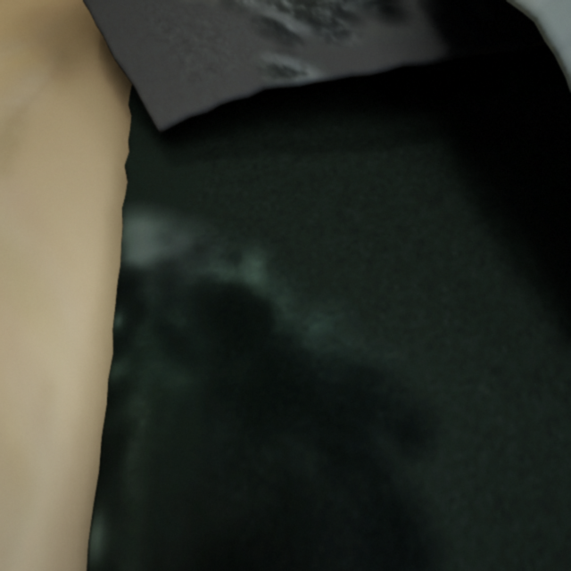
| distance from camera to the surface at 540,520 | 10.9 centimetres |
| distance from camera to the surface at 281,101 | 17.7 centimetres |
| viewer distance to the surface at 81,10 | 24.6 centimetres |
| nearer of the surface at 26,103 and the surface at 500,173 | the surface at 500,173 |
| the surface at 394,92 distance to camera | 17.2 centimetres |
| camera depth of the surface at 177,189 | 16.0 centimetres |
| Euclidean the surface at 281,101–the surface at 26,103 | 10.6 centimetres |
